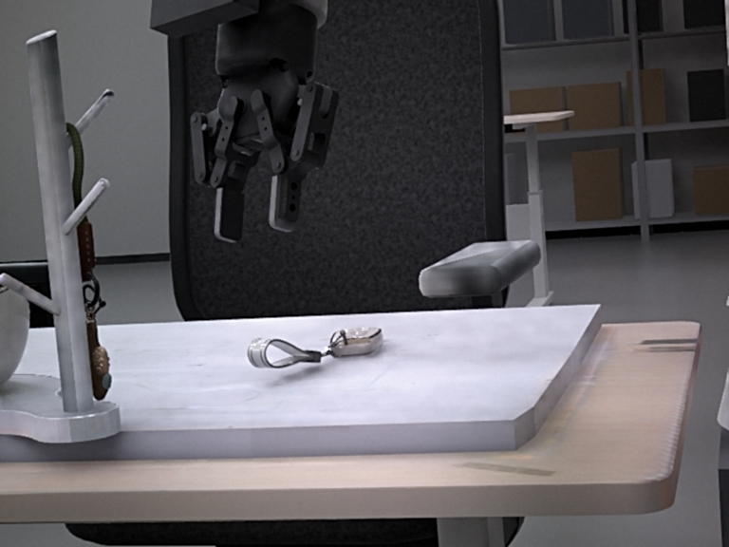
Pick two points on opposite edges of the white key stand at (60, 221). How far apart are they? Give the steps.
Physical size: about 24.2 cm
Endpoints: (60, 68), (60, 442)
Apparent size = 442 - 68 = 374 px
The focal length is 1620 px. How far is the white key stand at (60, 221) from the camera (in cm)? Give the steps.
Depth = focal length * physical size / apparent size = 1620 * 24.2 / 374 = 104.8 cm
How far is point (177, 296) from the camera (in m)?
2.208
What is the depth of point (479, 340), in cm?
133.9
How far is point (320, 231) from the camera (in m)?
2.200
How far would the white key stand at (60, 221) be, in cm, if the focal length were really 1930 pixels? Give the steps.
Depth = focal length * physical size / apparent size = 1930 * 24.2 / 374 = 124.9 cm
